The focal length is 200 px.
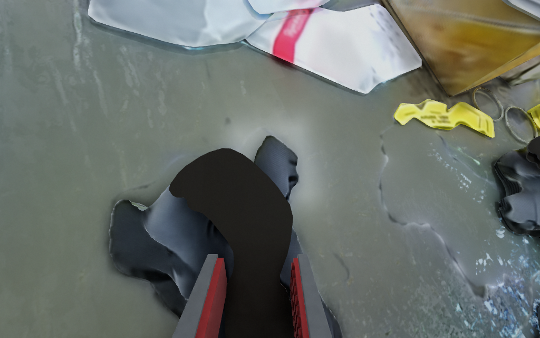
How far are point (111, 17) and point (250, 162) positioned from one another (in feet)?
0.72

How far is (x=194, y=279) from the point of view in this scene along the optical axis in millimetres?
131

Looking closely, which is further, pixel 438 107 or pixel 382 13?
pixel 382 13

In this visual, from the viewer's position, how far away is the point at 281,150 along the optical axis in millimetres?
190

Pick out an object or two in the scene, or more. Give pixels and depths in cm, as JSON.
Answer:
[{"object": "yellow strip", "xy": [432, 111], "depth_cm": 25.7}, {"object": "white plastic bag", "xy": [357, 43], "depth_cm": 26.2}, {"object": "loose rubber band", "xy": [536, 134], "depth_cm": 28.4}]

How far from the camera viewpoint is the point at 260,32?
0.24 m

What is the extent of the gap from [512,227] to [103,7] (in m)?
0.48

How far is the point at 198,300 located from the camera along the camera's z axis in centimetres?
7.8

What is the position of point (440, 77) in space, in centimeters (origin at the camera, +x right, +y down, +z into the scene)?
(23.2, -12.4, 27.8)

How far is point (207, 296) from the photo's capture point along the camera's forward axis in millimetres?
80

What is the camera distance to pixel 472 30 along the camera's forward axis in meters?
0.24

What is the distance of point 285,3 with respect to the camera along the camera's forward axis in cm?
24.3

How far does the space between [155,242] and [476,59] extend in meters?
0.38

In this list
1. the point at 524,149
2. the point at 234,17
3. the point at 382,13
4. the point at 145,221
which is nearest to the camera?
the point at 145,221

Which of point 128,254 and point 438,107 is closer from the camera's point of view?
point 128,254

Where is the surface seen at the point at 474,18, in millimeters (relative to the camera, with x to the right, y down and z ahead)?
(234, -172, 234)

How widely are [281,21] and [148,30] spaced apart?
147mm

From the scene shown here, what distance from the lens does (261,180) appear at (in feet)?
0.38
